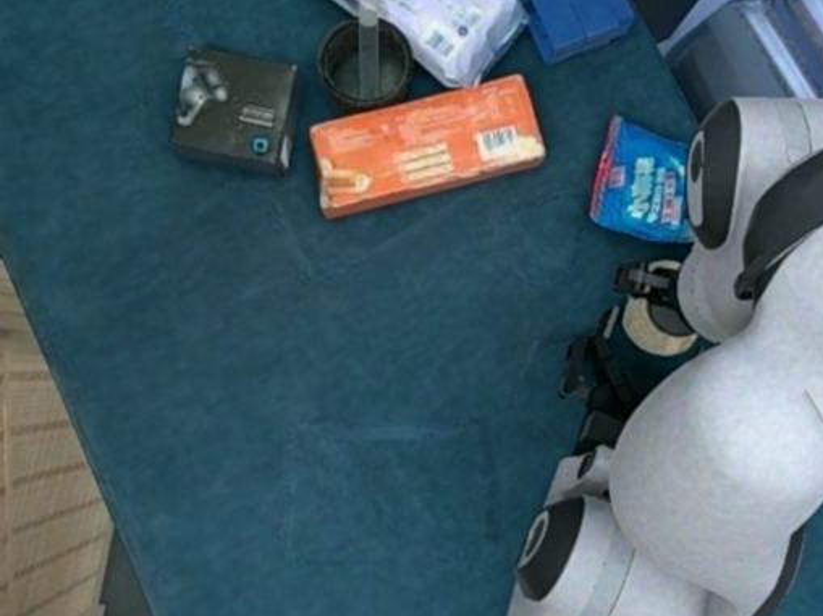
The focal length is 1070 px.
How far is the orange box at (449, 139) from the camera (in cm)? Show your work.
Physical size ≈ 22.2 cm
Opposite edges: (318, 172), (534, 118)
Size in pixels = sqrt((534 - 318)^2 + (172 - 118)^2) = 223 px
Depth = focal length * physical size / size in pixels = 1070 * 22.2 / 223 = 106.5 cm
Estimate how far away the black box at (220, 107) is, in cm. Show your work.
Physical size ≈ 11.6 cm
Opposite edges: (178, 99), (295, 122)
Size in pixels = sqrt((295 - 178)^2 + (122 - 99)^2) = 119 px
Depth = focal length * physical size / size in pixels = 1070 * 11.6 / 119 = 104.3 cm
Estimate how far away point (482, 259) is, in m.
1.105
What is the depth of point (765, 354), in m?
0.565
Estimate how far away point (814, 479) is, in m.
0.542
